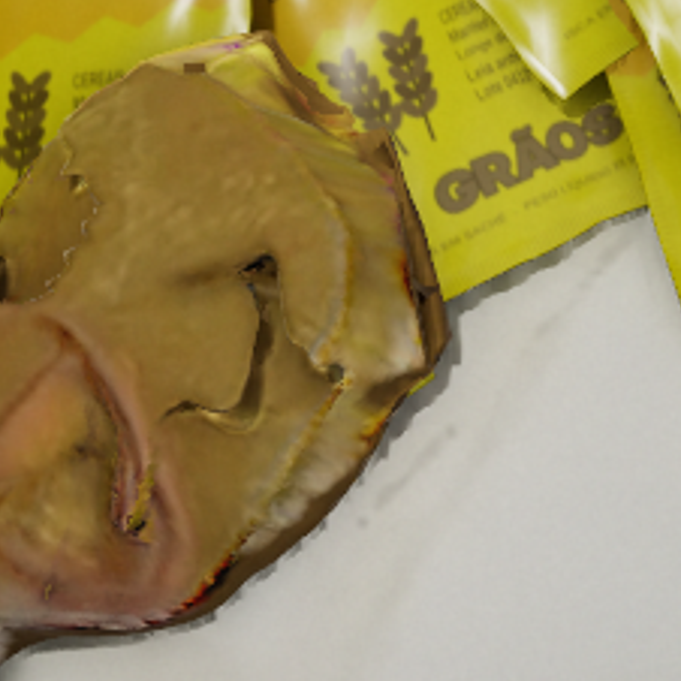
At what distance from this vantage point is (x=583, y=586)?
370 millimetres

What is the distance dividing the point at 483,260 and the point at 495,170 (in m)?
0.021

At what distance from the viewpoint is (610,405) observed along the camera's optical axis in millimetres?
374

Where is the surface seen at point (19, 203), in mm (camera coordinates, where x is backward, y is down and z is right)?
(-354, -29, -68)

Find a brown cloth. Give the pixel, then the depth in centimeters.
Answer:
(85, 420), 34.8 centimeters

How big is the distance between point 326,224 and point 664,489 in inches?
3.95

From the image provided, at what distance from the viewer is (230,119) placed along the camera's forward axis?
342 mm

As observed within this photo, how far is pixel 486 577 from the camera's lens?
0.372m

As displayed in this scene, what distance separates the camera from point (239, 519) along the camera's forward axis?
35.2 cm

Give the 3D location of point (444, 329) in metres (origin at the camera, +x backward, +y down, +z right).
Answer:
(-0.367, -0.002, 0.023)

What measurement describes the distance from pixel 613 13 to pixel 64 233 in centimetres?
13.1

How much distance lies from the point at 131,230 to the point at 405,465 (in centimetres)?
8.3

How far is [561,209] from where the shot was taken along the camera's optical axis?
373 mm

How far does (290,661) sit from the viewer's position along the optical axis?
0.373 metres

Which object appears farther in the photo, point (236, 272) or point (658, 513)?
point (658, 513)

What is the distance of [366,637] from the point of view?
372 mm
